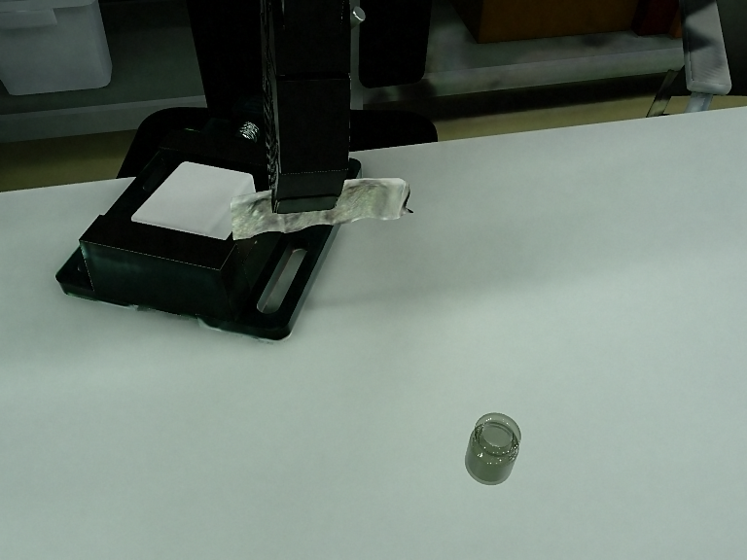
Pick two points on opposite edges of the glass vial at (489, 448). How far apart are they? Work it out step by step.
True size ≈ 2.1 cm
Edges: (469, 443), (517, 455)
Size in pixels = √((517 - 469)² + (455 - 443)²) = 49 px
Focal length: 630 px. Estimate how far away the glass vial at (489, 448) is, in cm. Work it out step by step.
Depth = focal length · true size / size in pixels = 630 · 2.1 / 49 = 27.0 cm
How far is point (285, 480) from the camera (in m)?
0.281
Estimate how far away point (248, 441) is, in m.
0.293
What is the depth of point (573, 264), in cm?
37.3
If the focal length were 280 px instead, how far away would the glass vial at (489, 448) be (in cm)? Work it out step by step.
Depth = focal length · true size / size in pixels = 280 · 2.1 / 49 = 12.0 cm
